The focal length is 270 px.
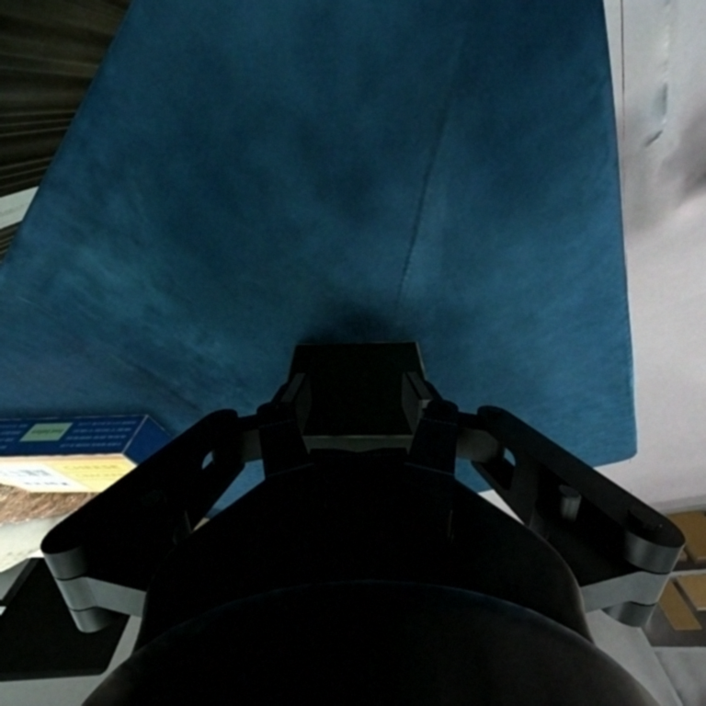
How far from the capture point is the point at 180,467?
7.8 centimetres

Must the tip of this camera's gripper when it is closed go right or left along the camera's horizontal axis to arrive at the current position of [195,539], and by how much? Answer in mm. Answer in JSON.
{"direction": "left", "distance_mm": 36}

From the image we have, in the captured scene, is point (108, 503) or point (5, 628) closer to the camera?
point (108, 503)

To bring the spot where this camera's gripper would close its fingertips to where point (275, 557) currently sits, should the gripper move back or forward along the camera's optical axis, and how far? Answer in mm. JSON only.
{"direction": "back", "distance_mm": 99}

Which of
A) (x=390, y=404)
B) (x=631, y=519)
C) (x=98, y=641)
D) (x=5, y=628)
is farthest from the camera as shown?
(x=98, y=641)

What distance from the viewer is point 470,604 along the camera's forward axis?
0.025m

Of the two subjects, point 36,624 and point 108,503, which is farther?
point 36,624

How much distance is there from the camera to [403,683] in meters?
0.019

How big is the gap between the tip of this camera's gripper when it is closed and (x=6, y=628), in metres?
1.598

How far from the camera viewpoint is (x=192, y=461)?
0.083 metres

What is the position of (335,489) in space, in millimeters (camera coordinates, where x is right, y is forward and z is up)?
(-5, 70, -35)

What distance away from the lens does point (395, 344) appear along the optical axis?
223 millimetres

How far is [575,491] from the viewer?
0.219 ft

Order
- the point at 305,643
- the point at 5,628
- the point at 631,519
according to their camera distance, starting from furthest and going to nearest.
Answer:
the point at 5,628, the point at 631,519, the point at 305,643

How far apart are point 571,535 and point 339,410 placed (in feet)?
0.423

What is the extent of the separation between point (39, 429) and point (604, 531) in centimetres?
46.5

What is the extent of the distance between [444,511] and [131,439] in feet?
1.117

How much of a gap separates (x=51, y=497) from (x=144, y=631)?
52.2cm

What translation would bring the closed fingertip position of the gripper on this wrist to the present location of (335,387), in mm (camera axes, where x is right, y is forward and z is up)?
(-14, 39, -3)

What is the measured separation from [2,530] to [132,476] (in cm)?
52.1

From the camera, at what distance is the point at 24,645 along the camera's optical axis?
0.884m

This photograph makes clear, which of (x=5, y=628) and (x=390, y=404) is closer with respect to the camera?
(x=390, y=404)

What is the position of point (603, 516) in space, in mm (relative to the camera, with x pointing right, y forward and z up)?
(57, 61, -37)

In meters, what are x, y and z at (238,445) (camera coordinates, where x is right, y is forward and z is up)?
(-0.044, 0.103, -0.036)

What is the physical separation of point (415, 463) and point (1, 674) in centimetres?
165.7

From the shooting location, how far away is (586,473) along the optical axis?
72mm

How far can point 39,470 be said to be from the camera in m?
0.291
